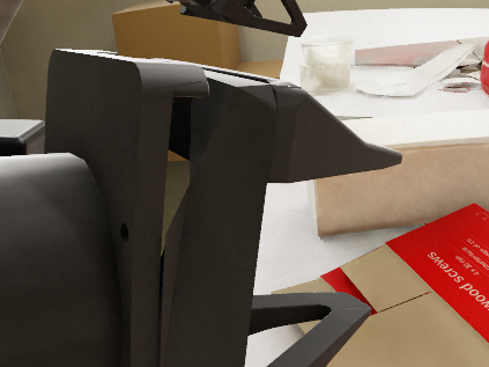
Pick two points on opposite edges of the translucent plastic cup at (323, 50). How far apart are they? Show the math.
True size: about 8.4 cm
Endpoints: (302, 52), (352, 48)
Size in the image = sqrt((352 - 302)^2 + (52 - 48)^2) = 50 px
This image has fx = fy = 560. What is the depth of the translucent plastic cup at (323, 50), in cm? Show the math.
Distance = focal length * true size / size in the image = 560 * 8.4 / 50 = 94.1 cm
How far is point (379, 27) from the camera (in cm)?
147.1
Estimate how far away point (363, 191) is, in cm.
48.7
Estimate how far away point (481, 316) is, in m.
0.354
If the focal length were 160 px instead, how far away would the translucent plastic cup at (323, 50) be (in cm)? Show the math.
Distance = focal length * true size / size in the image = 160 * 8.4 / 50 = 26.9 cm
